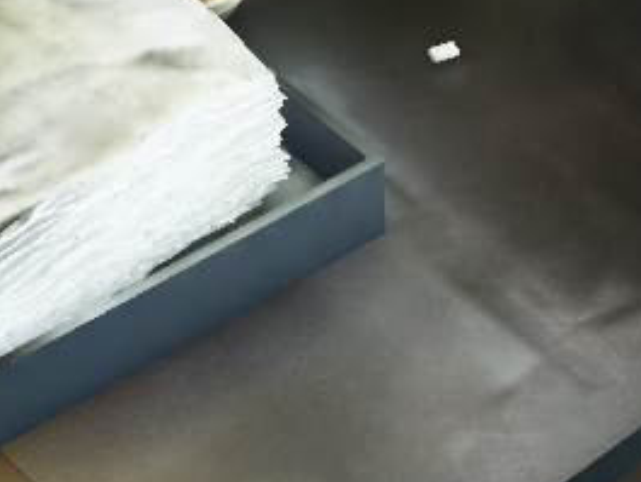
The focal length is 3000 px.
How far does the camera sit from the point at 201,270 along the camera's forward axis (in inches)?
49.35

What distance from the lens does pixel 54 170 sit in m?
1.22

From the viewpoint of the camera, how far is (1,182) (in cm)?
121.7

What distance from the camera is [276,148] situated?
4.257 feet

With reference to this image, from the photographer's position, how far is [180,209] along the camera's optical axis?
4.167ft

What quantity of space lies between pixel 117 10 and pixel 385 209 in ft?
0.48

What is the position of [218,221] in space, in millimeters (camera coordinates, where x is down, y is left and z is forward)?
(-8, 43, 1284)

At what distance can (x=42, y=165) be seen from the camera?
48.25 inches

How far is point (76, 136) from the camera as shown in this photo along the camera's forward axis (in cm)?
124.3

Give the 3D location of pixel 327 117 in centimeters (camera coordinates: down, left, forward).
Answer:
(-5.4, -0.3, 131.0)

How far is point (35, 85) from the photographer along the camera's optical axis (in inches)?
49.84

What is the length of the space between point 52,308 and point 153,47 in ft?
0.41

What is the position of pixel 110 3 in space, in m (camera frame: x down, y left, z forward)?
(-0.103, 0.092, 1.308)

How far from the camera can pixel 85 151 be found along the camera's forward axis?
4.059 ft
